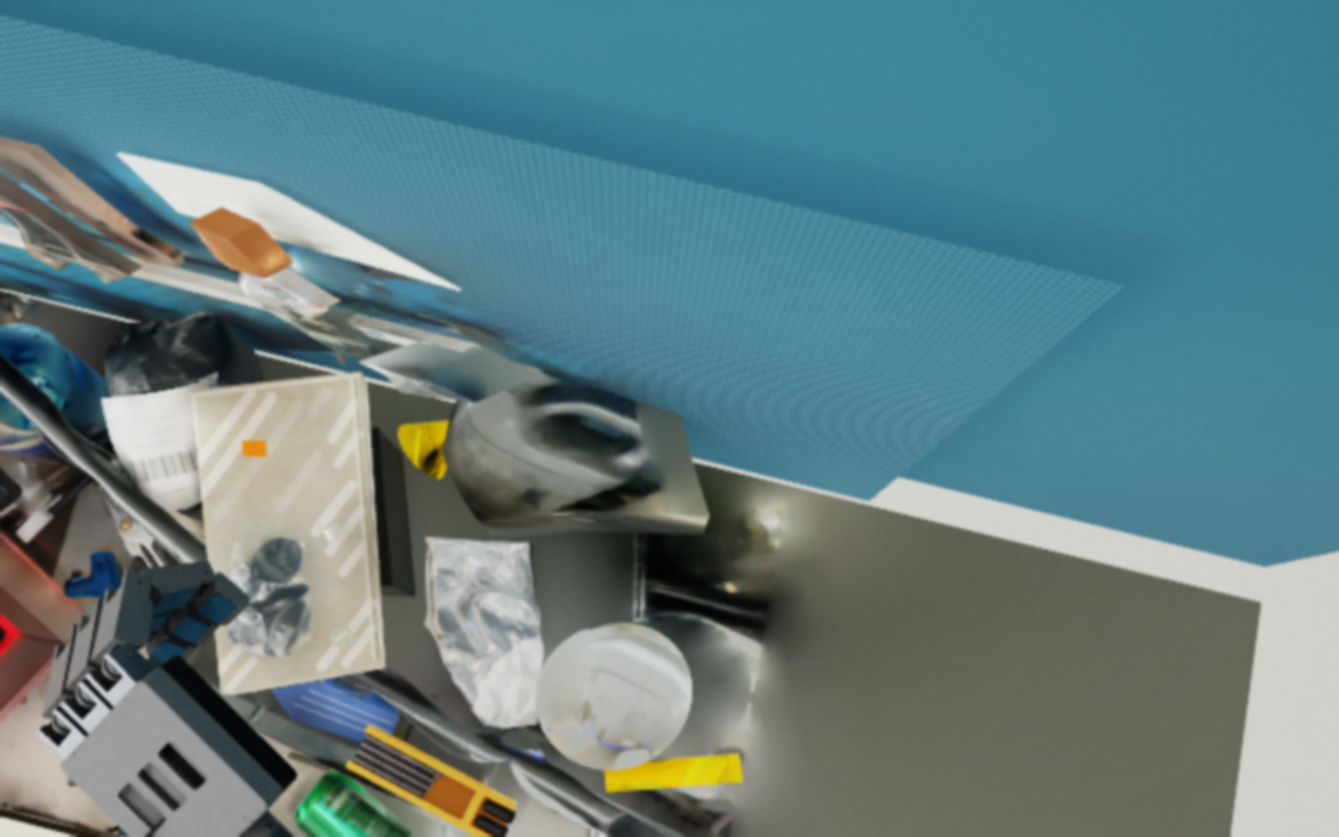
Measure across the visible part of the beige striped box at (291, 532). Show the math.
Real span: about 14.3 cm
Opposite edges: (206, 541), (376, 525)
Span in the image = sqrt((376 - 206)^2 + (541 - 525)^2) = 171 px
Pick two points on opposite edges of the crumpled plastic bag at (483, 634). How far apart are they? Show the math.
Real span: about 17.5 cm
Opposite edges: (483, 540), (483, 724)
Span in the image = 724 - 540 = 184 px
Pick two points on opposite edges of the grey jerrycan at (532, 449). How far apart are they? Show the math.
Real span: about 22.3 cm
Opposite edges: (443, 451), (688, 446)
Span in the image = sqrt((688 - 443)^2 + (451 - 446)^2) = 245 px
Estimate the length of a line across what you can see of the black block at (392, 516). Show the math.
Real span: about 14.9 cm
Opposite edges: (386, 436), (398, 596)
Span in the image = sqrt((398 - 386)^2 + (596 - 436)^2) = 160 px
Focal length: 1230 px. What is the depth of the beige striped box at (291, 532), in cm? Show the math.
Distance = focal length * real span / span in the image = 1230 * 14.3 / 171 = 102.9 cm
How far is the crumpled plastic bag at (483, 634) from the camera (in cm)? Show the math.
Distance = focal length * real span / span in the image = 1230 * 17.5 / 184 = 117.0 cm
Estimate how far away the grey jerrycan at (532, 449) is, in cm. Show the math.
Distance = focal length * real span / span in the image = 1230 * 22.3 / 245 = 112.0 cm
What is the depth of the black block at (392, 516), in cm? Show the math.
Distance = focal length * real span / span in the image = 1230 * 14.9 / 160 = 114.5 cm
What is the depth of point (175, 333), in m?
1.12
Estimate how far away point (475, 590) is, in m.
1.18
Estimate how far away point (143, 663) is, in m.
0.78
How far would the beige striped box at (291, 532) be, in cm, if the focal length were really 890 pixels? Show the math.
Distance = focal length * real span / span in the image = 890 * 14.3 / 171 = 74.4 cm
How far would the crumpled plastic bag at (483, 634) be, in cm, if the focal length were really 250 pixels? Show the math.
Distance = focal length * real span / span in the image = 250 * 17.5 / 184 = 23.8 cm
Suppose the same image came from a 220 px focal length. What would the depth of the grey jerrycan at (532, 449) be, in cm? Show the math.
Distance = focal length * real span / span in the image = 220 * 22.3 / 245 = 20.0 cm
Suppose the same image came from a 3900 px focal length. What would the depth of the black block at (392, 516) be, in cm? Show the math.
Distance = focal length * real span / span in the image = 3900 * 14.9 / 160 = 363.2 cm
